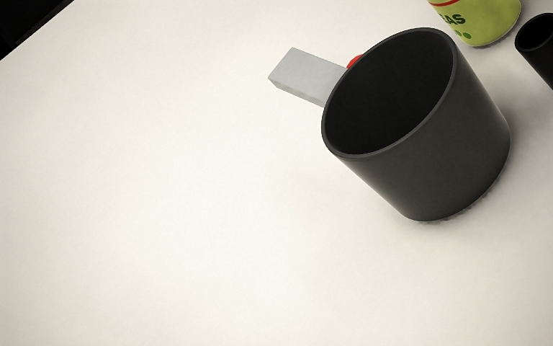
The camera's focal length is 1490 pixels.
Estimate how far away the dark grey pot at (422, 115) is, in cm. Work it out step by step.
Real size ≈ 8.9 cm
Edge pixels: (340, 160), (463, 56)
Size in pixels = √((463 − 340)² + (160 − 56)²) = 161 px
Depth = focal length × real size ÷ size in pixels = 1490 × 8.9 ÷ 161 = 82.4 cm
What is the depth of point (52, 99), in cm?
128.1
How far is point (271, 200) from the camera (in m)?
0.972
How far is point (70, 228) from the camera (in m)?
1.116
